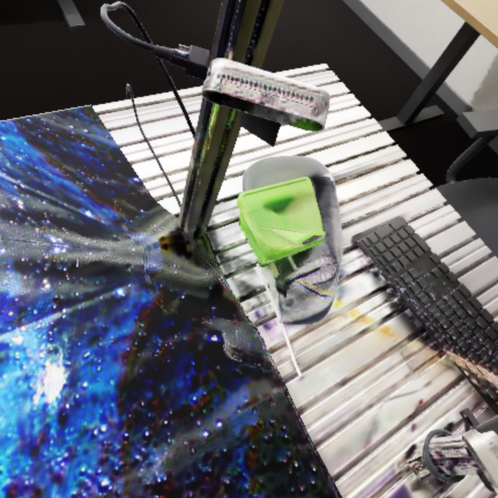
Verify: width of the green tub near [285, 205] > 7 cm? Yep
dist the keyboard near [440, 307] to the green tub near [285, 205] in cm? 28.8 cm
